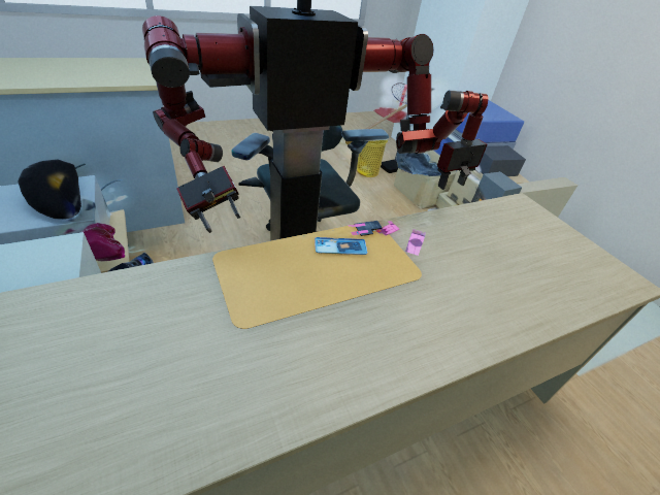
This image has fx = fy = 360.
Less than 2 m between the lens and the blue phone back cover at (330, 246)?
yes
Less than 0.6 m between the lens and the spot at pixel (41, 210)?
no
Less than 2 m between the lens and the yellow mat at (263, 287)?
yes
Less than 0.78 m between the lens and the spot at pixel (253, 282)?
no
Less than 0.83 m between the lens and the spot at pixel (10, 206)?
no
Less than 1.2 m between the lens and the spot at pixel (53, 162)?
no
